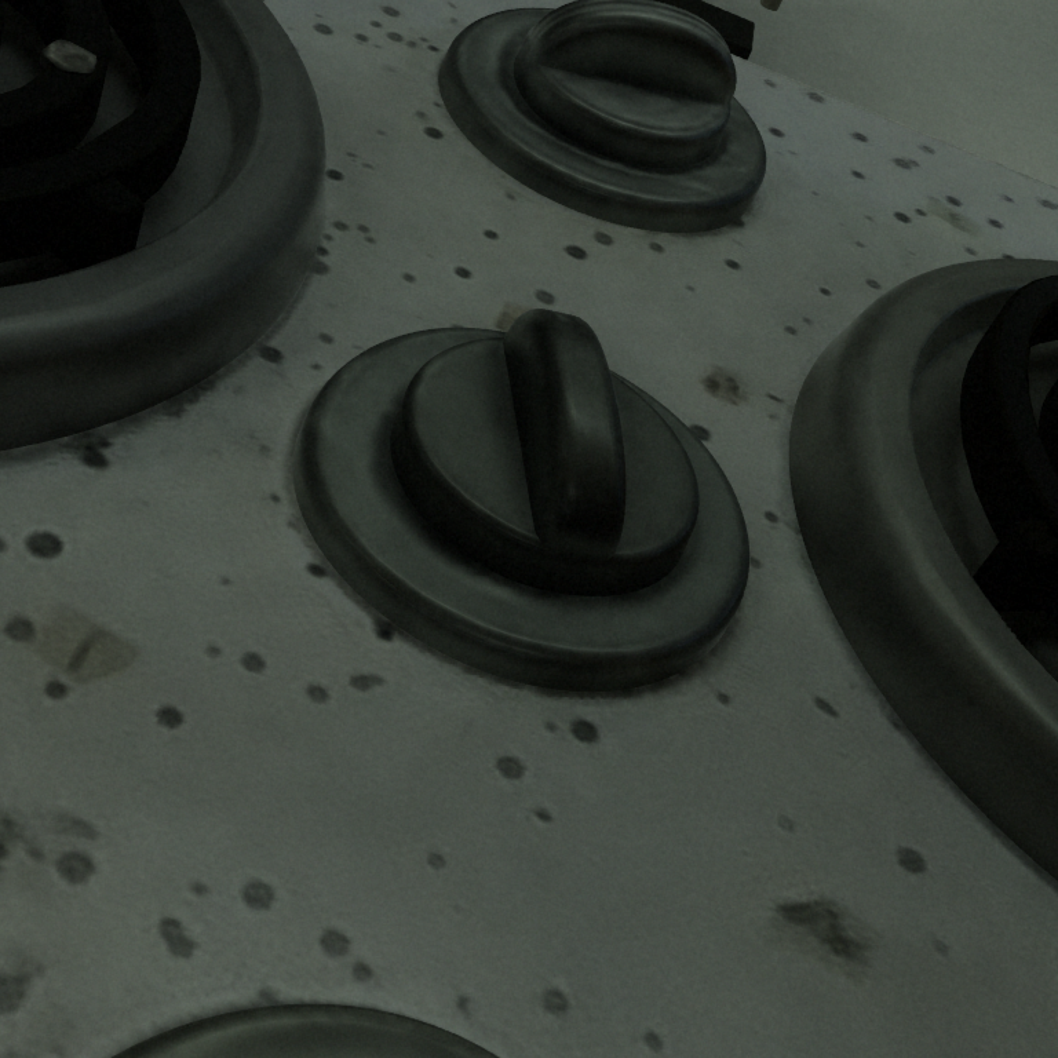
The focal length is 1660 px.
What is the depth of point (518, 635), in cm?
16.9
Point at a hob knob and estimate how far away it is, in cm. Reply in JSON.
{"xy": [619, 83], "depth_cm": 25.0}
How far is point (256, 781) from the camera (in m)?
0.150
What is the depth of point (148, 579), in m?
0.163
